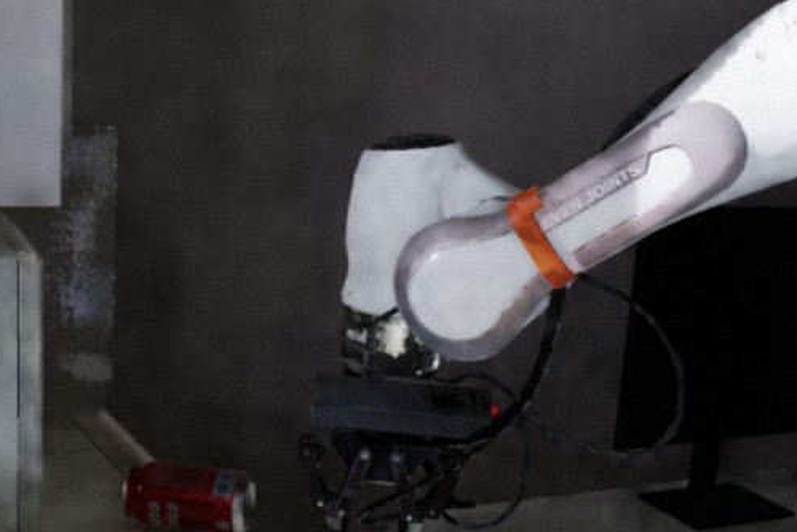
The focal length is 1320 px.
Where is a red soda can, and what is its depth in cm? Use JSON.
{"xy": [194, 494], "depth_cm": 130.0}
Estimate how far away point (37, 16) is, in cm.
93.7
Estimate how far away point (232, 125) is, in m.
1.695
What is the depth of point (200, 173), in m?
1.690
